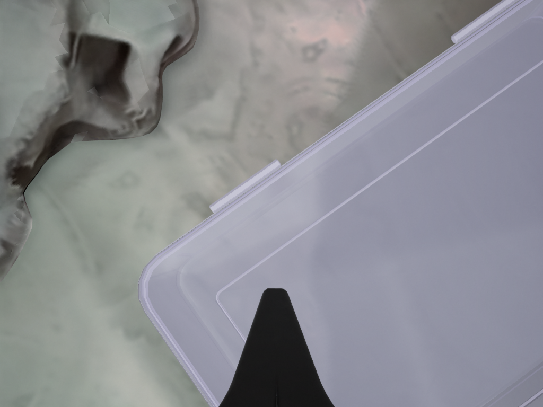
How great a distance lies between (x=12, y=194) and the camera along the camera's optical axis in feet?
0.565

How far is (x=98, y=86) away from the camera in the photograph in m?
0.167

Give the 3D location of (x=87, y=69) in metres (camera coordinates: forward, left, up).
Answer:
(0.151, 0.050, 0.037)

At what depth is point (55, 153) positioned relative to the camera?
18.0 cm

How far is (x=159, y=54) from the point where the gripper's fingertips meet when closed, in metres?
0.079

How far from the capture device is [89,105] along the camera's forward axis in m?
0.167

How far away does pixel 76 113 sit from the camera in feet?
0.546

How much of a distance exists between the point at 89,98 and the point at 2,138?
2.9 centimetres

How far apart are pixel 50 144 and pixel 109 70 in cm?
3.4

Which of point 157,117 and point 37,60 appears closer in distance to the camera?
point 37,60

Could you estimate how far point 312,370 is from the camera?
0.095 m

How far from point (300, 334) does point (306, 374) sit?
0.012 metres

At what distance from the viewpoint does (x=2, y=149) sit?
15.0 cm

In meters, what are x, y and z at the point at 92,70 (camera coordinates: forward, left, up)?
(0.155, 0.050, 0.037)

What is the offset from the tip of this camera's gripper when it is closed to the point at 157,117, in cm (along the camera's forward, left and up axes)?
(5.2, 3.8, 5.1)

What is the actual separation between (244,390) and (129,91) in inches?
4.17

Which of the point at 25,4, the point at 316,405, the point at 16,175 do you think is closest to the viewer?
the point at 316,405

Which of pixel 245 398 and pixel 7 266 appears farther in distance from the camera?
pixel 7 266

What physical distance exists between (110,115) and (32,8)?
0.141 feet

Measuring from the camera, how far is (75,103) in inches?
6.14

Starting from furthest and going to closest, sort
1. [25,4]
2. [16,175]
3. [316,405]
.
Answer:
[16,175]
[25,4]
[316,405]

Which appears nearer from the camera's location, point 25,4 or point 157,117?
point 25,4

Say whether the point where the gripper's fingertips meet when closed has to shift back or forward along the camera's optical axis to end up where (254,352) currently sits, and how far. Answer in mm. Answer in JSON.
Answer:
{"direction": "back", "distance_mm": 27}

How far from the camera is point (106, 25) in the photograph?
0.474 ft

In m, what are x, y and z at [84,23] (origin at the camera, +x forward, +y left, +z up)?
(0.140, 0.047, 0.046)
